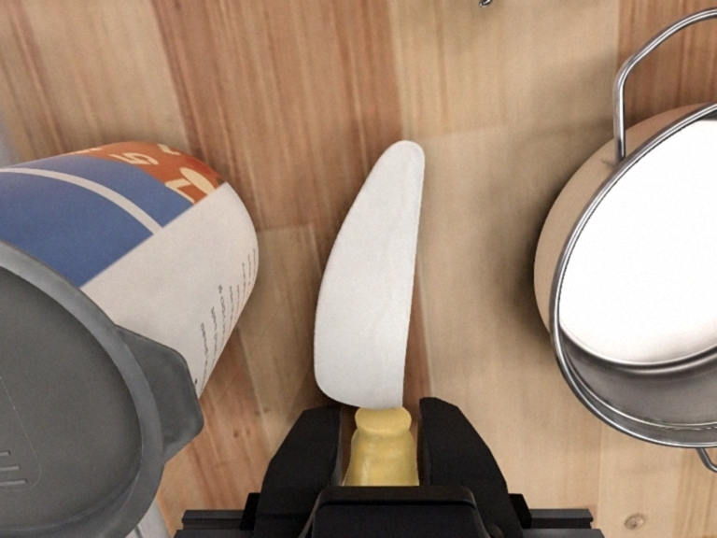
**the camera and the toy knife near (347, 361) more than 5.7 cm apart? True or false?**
true

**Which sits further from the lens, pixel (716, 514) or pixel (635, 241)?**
pixel (716, 514)

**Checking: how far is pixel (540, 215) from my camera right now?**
14 cm

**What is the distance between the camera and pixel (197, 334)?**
8 cm

